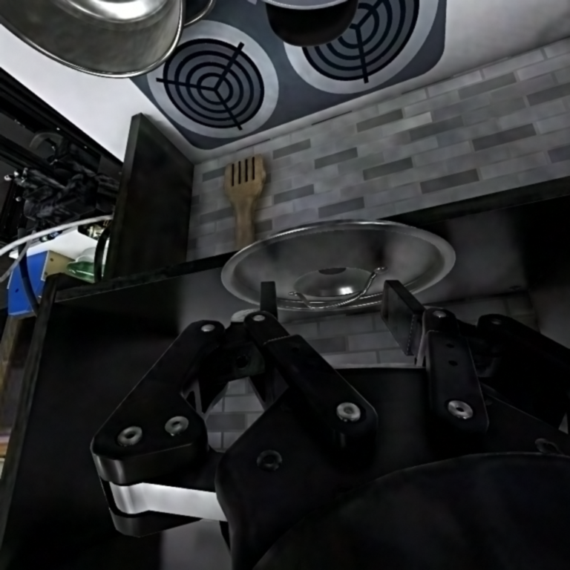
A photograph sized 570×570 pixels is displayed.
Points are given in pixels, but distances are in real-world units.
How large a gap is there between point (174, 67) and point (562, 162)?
1.050 feet

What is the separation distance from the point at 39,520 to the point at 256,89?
0.36 meters

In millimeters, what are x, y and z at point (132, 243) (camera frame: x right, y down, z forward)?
(-134, -37, 291)

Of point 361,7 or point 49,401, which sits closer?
point 49,401

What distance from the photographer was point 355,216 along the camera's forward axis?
0.970 feet

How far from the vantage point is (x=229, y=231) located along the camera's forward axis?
0.35m

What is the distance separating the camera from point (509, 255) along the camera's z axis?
17.2 cm

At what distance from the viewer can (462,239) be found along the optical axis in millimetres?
152

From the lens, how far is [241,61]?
0.929ft

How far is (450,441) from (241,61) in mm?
317

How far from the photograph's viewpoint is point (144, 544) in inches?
8.50

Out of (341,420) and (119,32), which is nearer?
(341,420)

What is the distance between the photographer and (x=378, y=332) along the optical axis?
0.843ft

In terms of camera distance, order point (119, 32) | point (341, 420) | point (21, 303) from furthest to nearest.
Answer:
point (21, 303), point (119, 32), point (341, 420)

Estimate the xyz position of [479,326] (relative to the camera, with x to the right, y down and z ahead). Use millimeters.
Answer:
(72, 15, 122)

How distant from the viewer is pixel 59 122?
0.39m

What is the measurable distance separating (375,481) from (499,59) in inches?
14.78

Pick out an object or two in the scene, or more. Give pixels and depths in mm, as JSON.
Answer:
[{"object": "wooden spatula", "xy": [246, 174], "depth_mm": 347}]
